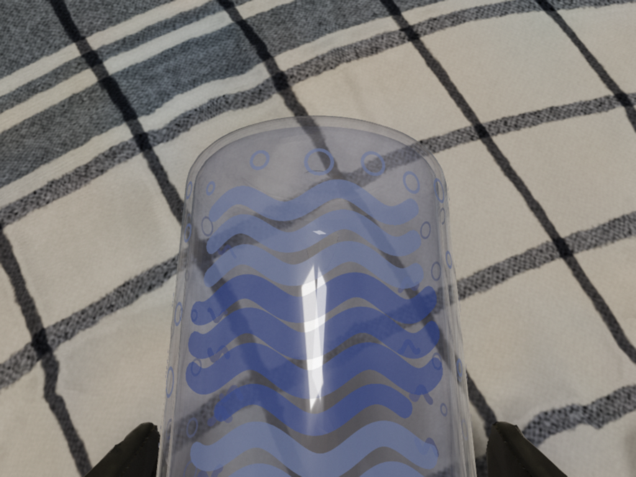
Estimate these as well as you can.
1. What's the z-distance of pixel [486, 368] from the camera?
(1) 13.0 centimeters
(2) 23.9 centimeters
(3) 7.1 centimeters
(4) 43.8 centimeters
(1) 13.0 centimeters
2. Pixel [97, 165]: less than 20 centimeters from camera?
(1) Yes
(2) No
(1) Yes
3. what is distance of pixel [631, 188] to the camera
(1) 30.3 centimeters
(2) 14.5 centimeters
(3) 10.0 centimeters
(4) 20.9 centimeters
(2) 14.5 centimeters
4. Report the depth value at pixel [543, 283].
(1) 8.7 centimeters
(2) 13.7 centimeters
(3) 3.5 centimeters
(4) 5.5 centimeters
(2) 13.7 centimeters
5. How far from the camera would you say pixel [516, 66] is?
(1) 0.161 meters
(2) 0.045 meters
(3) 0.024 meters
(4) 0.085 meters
(1) 0.161 meters
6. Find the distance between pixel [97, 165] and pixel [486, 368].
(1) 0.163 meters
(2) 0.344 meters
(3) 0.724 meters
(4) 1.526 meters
(1) 0.163 meters
